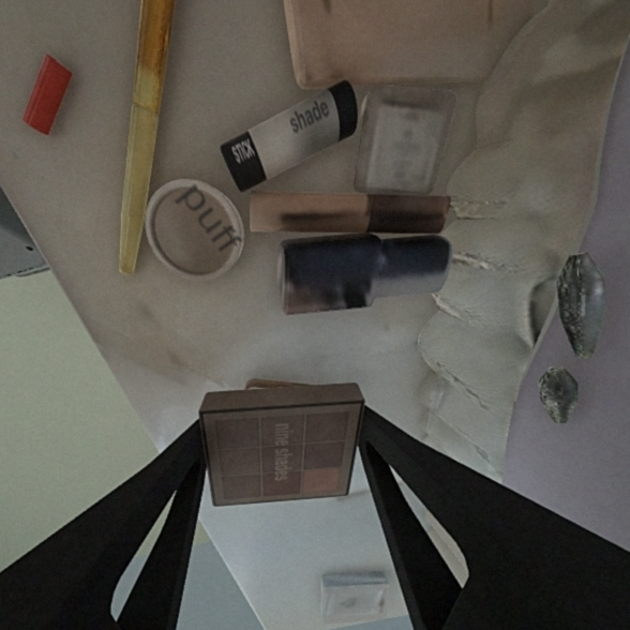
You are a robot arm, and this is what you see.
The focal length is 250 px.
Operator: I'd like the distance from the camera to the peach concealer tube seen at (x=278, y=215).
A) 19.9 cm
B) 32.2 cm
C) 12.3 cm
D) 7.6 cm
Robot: C
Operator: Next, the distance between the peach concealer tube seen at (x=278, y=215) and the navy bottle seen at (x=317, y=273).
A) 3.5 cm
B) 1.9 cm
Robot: A
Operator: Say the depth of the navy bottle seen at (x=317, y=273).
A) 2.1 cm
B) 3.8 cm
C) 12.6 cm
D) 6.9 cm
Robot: C
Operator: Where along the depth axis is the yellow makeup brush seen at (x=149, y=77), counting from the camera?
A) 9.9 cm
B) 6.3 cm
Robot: A
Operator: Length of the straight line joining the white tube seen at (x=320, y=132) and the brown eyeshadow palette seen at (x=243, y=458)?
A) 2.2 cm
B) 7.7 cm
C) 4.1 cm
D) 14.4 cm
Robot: D
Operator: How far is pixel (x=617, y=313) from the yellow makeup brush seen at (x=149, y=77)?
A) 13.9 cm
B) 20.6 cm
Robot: B
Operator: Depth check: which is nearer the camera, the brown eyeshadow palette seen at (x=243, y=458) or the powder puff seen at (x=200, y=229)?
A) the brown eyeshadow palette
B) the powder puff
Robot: A
